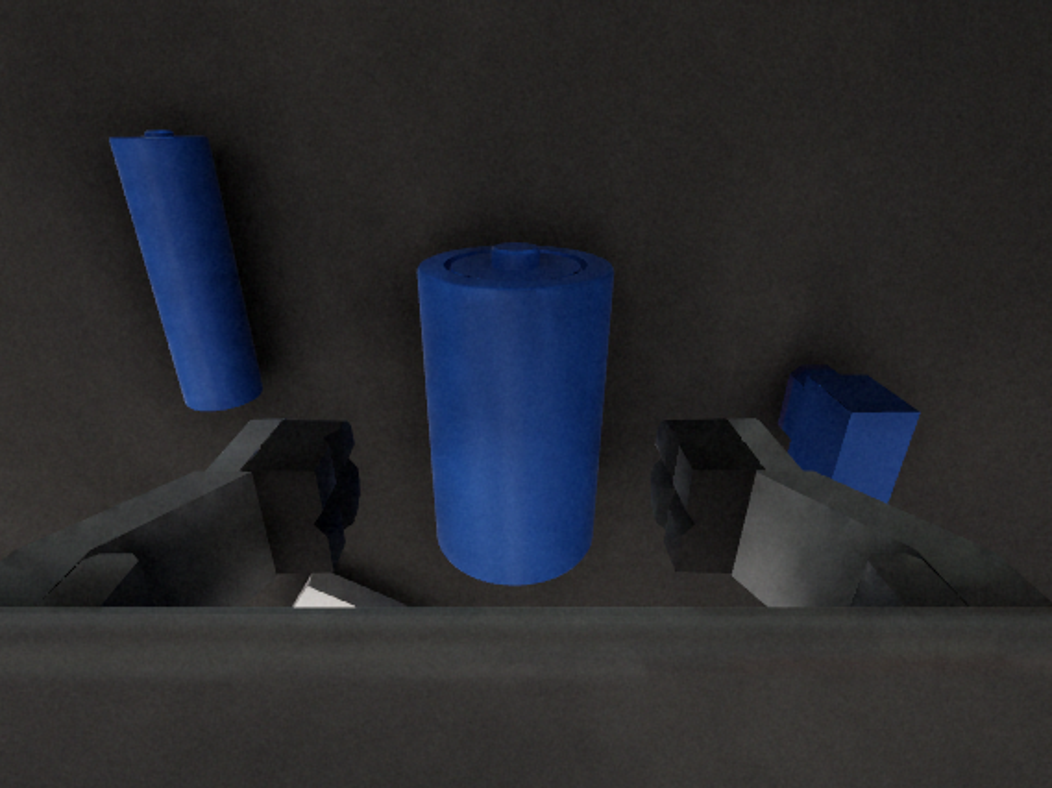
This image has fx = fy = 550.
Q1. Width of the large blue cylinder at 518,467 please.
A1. 31 mm

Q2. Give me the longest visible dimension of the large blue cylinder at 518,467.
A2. 62 mm

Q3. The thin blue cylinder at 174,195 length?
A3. 50 mm

